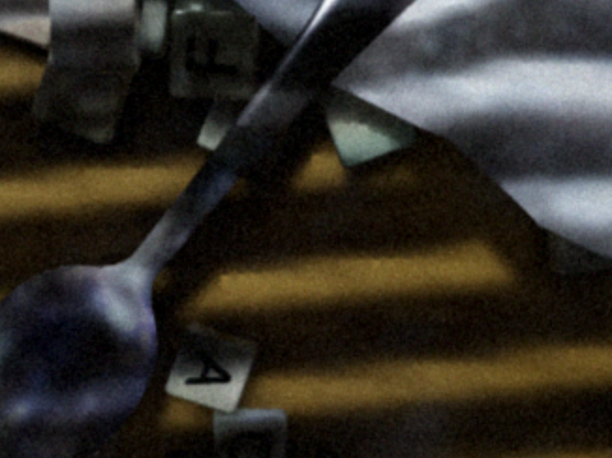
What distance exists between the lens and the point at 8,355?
10.4 centimetres

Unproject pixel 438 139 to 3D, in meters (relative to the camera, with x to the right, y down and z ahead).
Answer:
(0.032, -0.023, 0.107)

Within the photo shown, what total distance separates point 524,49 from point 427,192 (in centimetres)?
3.8

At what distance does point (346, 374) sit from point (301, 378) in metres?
0.01

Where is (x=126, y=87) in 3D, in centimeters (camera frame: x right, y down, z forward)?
(-4.2, -3.3, 9.2)

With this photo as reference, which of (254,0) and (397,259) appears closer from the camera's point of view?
(254,0)

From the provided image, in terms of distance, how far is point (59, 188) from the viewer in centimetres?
10.1

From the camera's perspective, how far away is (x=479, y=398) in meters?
0.13

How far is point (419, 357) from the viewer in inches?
4.81

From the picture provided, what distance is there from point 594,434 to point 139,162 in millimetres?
139

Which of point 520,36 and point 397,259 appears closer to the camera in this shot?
point 520,36

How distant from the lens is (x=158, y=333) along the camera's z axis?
0.11m

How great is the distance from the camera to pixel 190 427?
0.399 ft

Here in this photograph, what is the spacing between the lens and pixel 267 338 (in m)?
0.12

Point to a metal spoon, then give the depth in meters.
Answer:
(79, 321), 0.109 meters

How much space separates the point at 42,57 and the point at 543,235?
130 millimetres

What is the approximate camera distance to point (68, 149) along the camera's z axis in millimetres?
98
